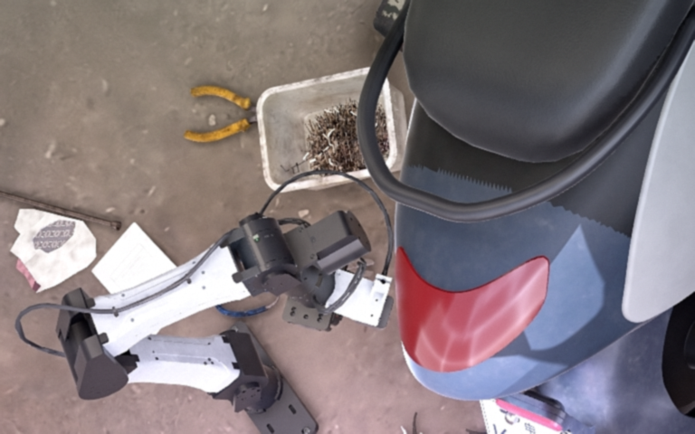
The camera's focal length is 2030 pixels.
* **distance from camera to the torn white packaging at [34, 236] (m):** 2.98
* **the blue handled scissors at [252, 311] depth value (m):** 2.80
* **distance the torn white packaging at [34, 236] to the point at [385, 143] (m):** 0.57
* **distance the yellow handled cutting pliers at [244, 122] to the blue handled scissors at [252, 311] (m):** 0.28
* **sensor-to-yellow handled cutting pliers at [244, 122] distance (m):** 2.88
* **distance camera to the point at [385, 143] (m):** 2.75
* **the point at [127, 234] camera depth (m):** 2.92
* **distance the point at [0, 199] to the point at [143, 178] (m):** 0.24
